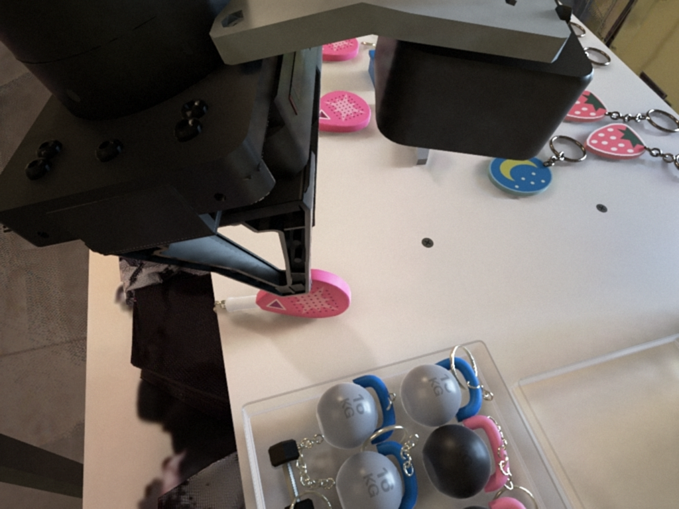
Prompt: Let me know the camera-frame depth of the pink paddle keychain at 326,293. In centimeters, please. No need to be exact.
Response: 22

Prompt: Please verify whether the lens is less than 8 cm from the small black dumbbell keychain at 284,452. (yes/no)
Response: no

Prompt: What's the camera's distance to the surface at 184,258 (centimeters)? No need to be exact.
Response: 14

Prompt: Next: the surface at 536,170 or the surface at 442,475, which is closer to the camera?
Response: surface at 442,475

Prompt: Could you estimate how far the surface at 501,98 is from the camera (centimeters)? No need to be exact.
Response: 9

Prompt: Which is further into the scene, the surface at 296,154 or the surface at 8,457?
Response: surface at 8,457

